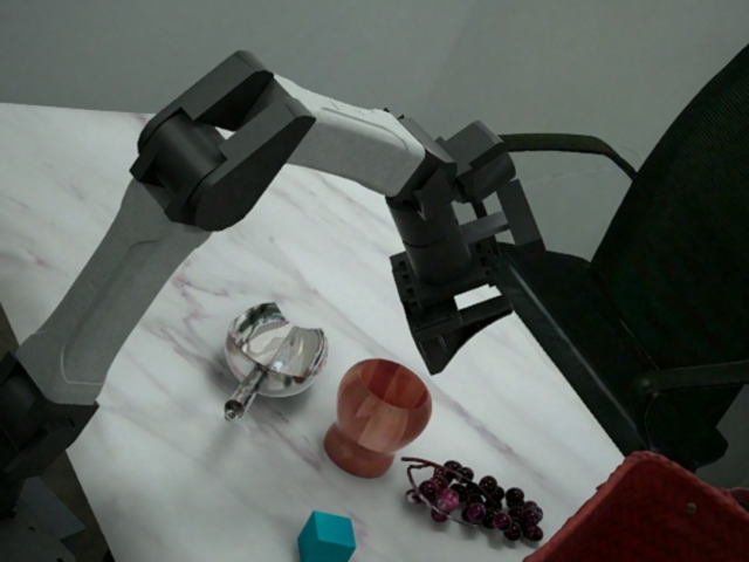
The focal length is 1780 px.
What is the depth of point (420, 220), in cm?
165.4
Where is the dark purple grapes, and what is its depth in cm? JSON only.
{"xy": [514, 522], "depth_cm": 181.3}
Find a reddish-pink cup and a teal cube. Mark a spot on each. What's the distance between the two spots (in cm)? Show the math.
Reddish-pink cup: pixel (362, 429), depth ≈ 175.5 cm
Teal cube: pixel (328, 537), depth ≈ 164.1 cm
Gap across the image ≈ 9.6 cm
Depth gap = 175.5 - 164.1 = 11.4 cm
Distance = √(gap across the image² + depth gap²) = √(9.6² + 11.4²) = 14.9 cm
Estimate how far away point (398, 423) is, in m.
1.747
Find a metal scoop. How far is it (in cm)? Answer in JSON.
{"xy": [283, 371], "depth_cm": 187.5}
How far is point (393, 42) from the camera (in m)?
3.370
